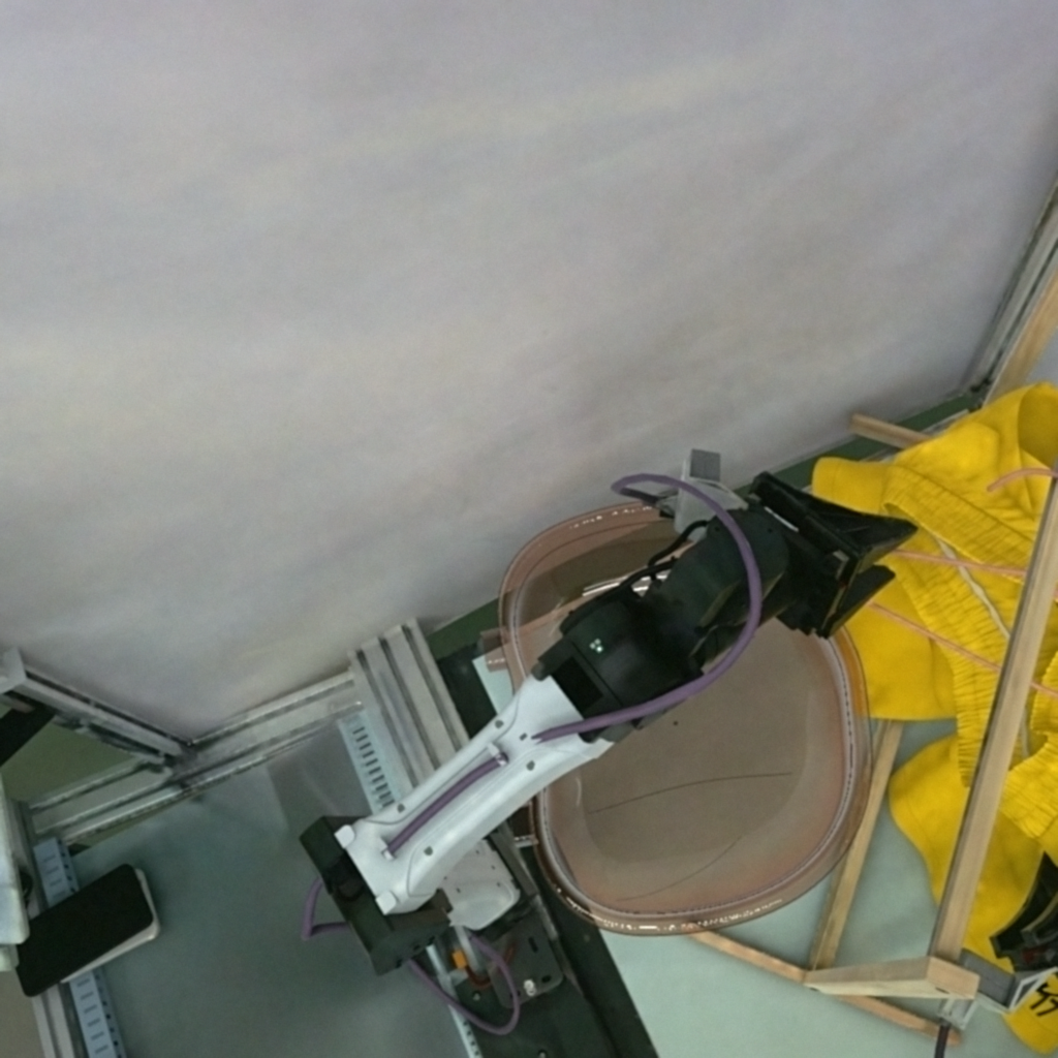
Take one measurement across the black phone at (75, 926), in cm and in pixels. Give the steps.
Actual span ≈ 7.6 cm
Opposite edges: (60, 901), (96, 959)
Span in the image = √((96 - 60)² + (959 - 901)²) = 68 px
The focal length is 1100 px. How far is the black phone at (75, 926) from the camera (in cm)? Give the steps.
Depth = focal length · actual span / span in the image = 1100 · 7.6 / 68 = 122.9 cm
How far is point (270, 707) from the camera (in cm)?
127.1
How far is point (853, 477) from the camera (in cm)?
117.1
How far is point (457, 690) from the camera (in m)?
1.267
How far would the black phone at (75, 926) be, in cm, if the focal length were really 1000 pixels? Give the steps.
Depth = focal length · actual span / span in the image = 1000 · 7.6 / 68 = 111.8 cm
